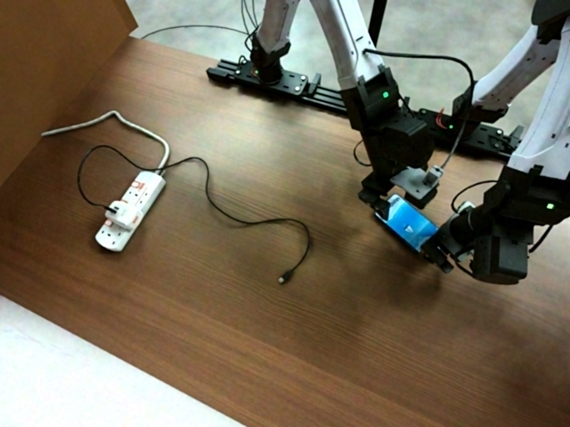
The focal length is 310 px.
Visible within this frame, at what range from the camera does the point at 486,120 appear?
64.1 cm

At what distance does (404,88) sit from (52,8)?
1.614 m

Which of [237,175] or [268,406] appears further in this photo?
[237,175]

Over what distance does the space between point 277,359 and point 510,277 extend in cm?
42.4

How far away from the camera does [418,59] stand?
1845 millimetres

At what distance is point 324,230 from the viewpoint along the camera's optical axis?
711 millimetres

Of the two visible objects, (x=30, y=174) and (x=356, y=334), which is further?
(x=30, y=174)

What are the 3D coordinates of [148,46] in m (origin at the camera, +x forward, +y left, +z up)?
(0.979, 0.427, 0.523)

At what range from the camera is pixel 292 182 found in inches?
30.05

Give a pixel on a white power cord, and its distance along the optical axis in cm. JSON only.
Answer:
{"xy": [151, 134], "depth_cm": 83.5}

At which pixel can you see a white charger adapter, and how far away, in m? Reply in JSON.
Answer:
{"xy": [128, 221], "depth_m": 0.687}

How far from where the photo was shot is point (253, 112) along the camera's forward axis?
33.55 inches

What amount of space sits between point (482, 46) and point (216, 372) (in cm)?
221.5

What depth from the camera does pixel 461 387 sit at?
0.577 meters

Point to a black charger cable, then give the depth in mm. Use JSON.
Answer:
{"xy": [233, 218], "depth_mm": 718}

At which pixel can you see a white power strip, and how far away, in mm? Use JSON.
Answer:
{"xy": [139, 191], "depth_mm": 752}

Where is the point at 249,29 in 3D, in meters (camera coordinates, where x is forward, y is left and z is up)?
(2.037, 0.230, 1.197)

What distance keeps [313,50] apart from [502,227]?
5.947ft

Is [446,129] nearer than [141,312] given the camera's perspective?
No

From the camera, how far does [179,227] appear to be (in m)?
0.738

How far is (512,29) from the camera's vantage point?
1.883 m
